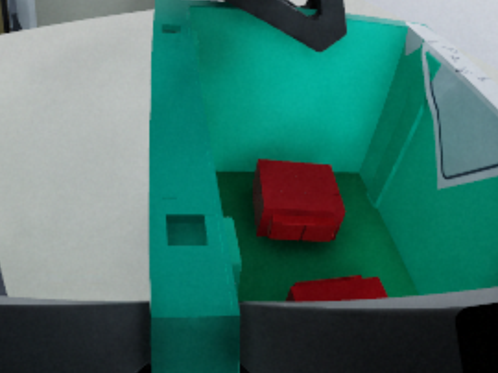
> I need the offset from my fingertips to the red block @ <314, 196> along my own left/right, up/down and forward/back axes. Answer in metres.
0.045 right, 0.012 up and 0.089 forward
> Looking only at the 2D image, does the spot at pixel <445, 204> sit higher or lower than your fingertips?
Higher.
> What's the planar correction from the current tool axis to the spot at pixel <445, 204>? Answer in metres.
0.088 right and 0.012 up
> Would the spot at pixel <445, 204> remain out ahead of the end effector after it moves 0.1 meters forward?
No.
